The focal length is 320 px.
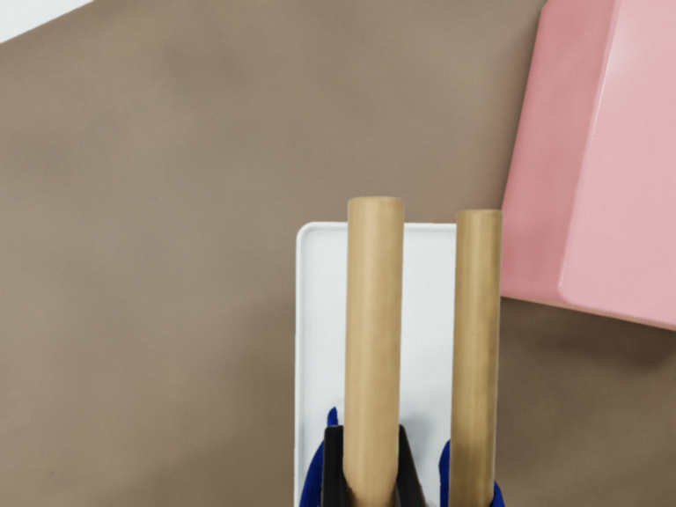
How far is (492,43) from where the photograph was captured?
0.35 m

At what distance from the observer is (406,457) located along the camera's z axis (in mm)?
93

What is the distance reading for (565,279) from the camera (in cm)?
25.1

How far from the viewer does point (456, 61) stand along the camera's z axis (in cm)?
34.8

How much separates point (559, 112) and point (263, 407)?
0.41m

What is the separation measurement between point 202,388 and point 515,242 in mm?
355

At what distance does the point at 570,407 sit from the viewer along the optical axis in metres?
0.35

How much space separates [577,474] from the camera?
0.35 metres

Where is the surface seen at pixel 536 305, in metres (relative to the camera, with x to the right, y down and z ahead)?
(0.215, 0.057, 0.352)

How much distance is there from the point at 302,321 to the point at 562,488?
372 mm

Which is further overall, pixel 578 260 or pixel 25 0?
pixel 25 0

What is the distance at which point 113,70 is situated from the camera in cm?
34.4

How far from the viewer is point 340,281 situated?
212mm

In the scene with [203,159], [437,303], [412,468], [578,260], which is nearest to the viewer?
[412,468]

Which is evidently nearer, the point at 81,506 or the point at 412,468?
the point at 412,468

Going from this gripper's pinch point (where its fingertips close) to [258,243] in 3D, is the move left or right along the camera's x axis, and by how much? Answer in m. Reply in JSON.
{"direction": "left", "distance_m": 0.094}

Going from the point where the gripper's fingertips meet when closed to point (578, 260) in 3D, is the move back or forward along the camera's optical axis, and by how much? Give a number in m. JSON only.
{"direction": "forward", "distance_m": 0.141}

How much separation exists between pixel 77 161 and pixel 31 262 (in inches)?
4.71

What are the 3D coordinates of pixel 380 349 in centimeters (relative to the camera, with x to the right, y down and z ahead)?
(1.1, 2.4, 8.2)

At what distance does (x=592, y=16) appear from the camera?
272 mm

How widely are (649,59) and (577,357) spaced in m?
0.28

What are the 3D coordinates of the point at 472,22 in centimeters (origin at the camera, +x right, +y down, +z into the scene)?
(14.4, -24.7, 34.8)

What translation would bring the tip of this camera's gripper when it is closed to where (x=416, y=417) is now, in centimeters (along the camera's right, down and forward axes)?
(4.3, 4.2, 10.5)

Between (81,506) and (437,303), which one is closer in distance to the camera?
(437,303)

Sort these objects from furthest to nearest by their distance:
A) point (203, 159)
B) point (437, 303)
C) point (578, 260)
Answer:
point (203, 159) > point (578, 260) > point (437, 303)

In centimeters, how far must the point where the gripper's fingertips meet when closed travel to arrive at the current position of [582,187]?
25.7

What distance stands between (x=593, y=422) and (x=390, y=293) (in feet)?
1.38
